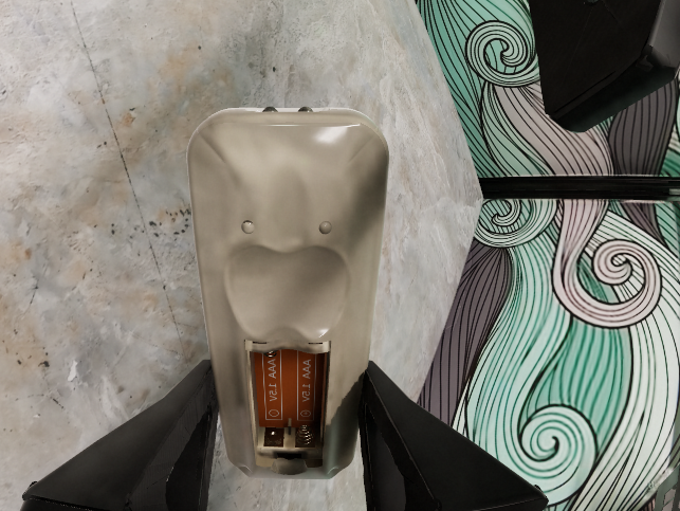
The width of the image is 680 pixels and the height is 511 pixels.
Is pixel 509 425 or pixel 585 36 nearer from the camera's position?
pixel 585 36

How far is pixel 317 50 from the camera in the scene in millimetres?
357

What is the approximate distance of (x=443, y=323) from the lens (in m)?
0.62

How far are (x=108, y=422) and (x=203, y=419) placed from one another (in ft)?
0.44

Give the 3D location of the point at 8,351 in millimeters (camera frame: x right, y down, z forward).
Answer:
(-158, 47, 167)

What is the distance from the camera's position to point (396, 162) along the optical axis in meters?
0.48

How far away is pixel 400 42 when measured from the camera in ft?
1.60

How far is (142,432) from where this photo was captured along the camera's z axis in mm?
83

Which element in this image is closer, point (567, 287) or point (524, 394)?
point (524, 394)

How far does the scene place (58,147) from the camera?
18.6cm

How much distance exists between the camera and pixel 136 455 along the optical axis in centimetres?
7.4

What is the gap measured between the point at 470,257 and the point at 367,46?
41.5 cm

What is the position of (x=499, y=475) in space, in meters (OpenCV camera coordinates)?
(0.031, 0.041, 0.072)

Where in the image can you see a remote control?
(302, 218)

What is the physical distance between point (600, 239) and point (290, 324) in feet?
2.23

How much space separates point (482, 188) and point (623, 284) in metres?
0.31

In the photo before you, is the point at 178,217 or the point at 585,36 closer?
the point at 585,36

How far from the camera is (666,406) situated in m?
0.43
